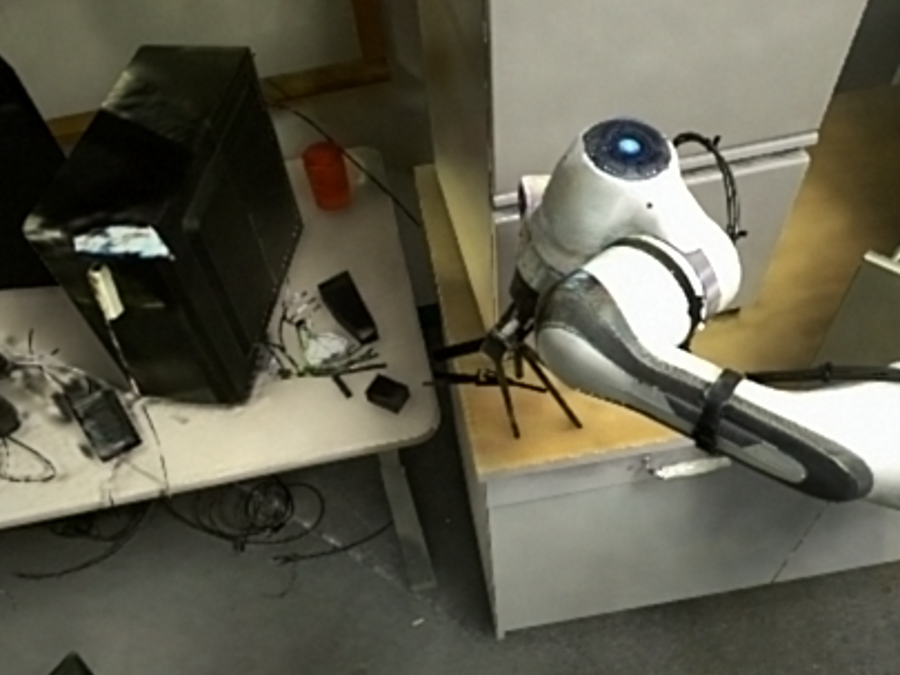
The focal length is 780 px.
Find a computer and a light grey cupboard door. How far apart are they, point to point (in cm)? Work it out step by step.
Computer: at (156, 229), depth: about 105.0 cm
Light grey cupboard door: at (627, 527), depth: about 133.1 cm
Gap across the image: about 85.2 cm
Depth gap = 133.1 - 105.0 = 28.1 cm
Distance = sqrt(gap across the image^2 + depth gap^2) = sqrt(85.2^2 + 28.1^2) = 89.7 cm
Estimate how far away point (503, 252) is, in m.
0.934
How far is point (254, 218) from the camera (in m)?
1.340
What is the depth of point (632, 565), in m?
1.480
